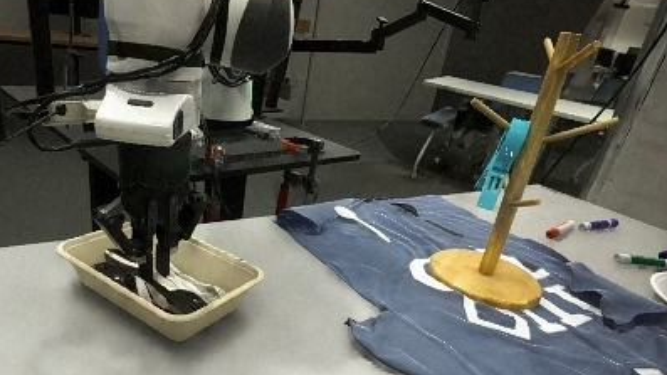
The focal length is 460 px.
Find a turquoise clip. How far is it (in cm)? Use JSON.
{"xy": [506, 157], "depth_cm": 62.1}
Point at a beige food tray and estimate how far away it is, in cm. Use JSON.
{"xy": [219, 266], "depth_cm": 59.0}
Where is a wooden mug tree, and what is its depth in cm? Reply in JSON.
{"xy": [519, 285], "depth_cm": 68.7}
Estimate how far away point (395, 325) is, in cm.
56.6
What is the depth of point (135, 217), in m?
0.487
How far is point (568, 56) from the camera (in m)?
0.563
